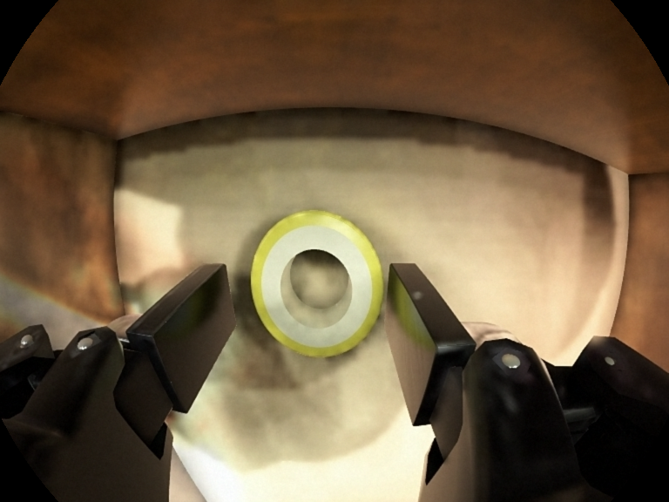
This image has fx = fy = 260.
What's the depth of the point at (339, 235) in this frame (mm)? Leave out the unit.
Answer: 64
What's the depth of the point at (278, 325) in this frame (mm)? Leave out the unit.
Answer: 68
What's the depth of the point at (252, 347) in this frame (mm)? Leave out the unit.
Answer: 86
